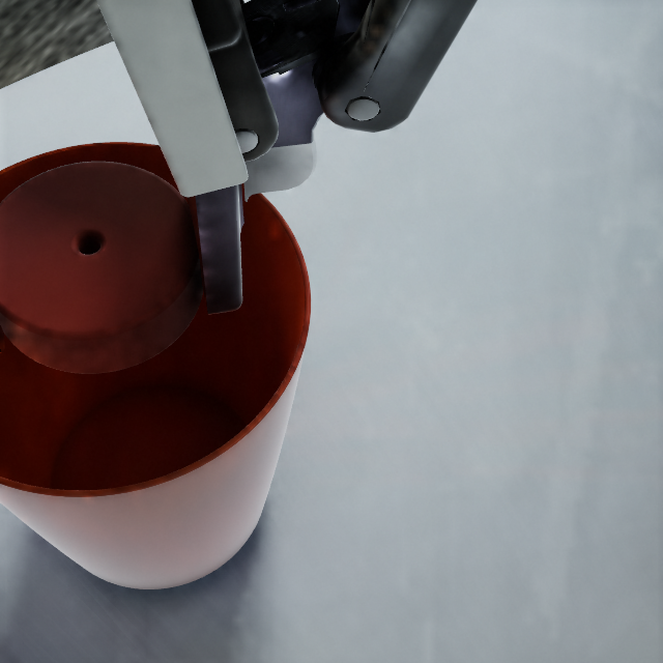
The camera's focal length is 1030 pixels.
Can you tell how much farther the camera is from pixel x=44, y=523 than from pixel x=432, y=48? -> Something like 5.7cm.
From the camera's point of view, which is nearer: pixel x=202, y=204 or pixel x=147, y=71? -> Pixel x=147, y=71, by the look of it.
How far is pixel x=27, y=169 from where the picture was taken? -> Close to 20.7cm.
Which is closer to the camera if you compare pixel x=277, y=243 and pixel x=196, y=82? -> The closer one is pixel x=196, y=82.
Not the pixel distance, the real one: how far is pixel x=27, y=169 from pixel x=147, y=71? -> It's about 9.7cm.
